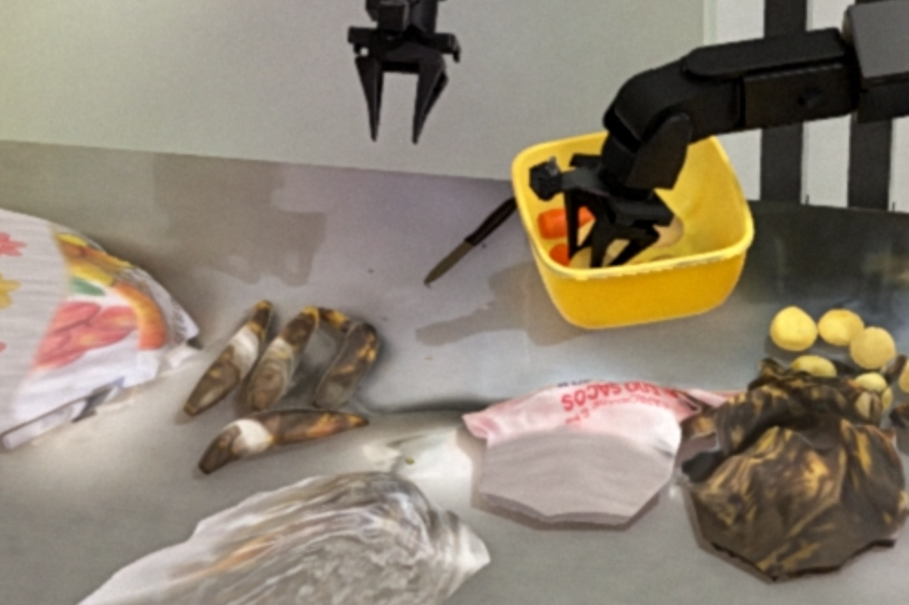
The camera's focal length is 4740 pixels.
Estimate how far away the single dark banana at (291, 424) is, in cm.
450.6
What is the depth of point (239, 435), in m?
4.389
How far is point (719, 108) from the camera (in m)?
4.419
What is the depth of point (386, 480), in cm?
428.3
